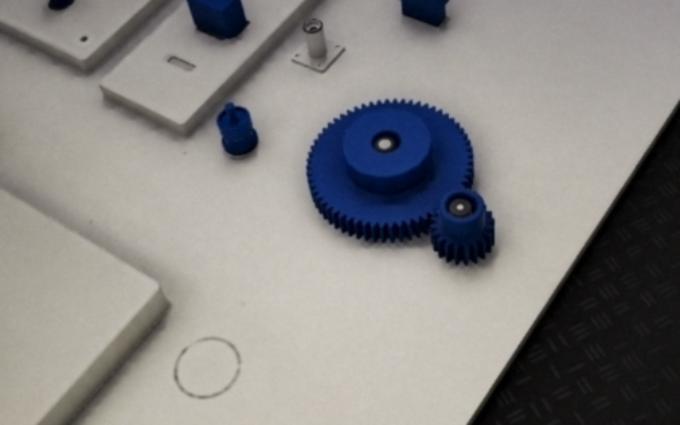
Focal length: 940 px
| range the blue small gear at column 457, row 241 to pixel column 535, row 201 (inches) | 1.5 |
| the large blue gear at column 402, row 205 depth (inches) | 13.4 |
| the blue small gear at column 457, row 241 range from camera (inches) | 12.9 |
| the small blue cylinder at column 241, row 137 camera range (inches) | 14.6 |
| estimated depth of the blue upright block at column 426, row 0 (inches) | 15.7 |
